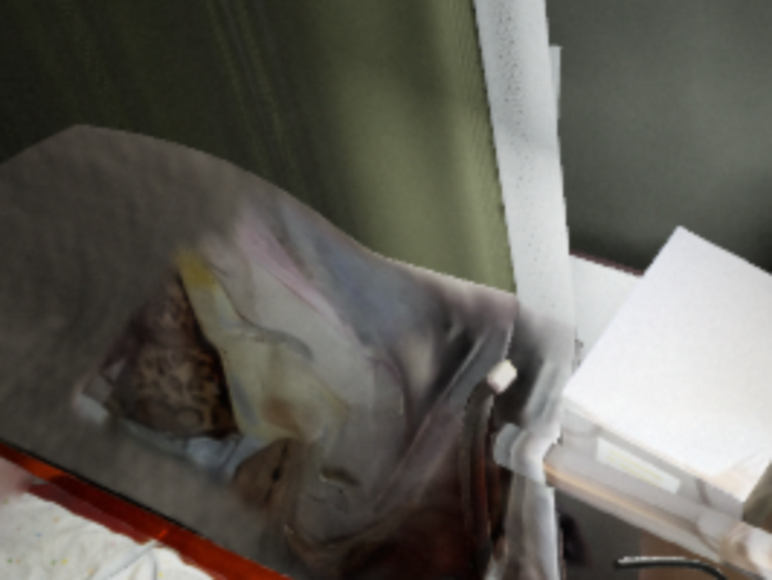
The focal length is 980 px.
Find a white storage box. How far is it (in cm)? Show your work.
Pixel: (718, 424)
Opposite edges: (656, 484), (767, 272)
Size in the image = √((767 − 656)² + (484 − 272)²) = 239 px
Real size ≈ 18.6 cm
Depth = focal length × real size ÷ size in the image = 980 × 18.6 ÷ 239 = 76.3 cm
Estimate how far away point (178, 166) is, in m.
1.33
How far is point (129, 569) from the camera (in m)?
1.03
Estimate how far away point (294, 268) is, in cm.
124.3
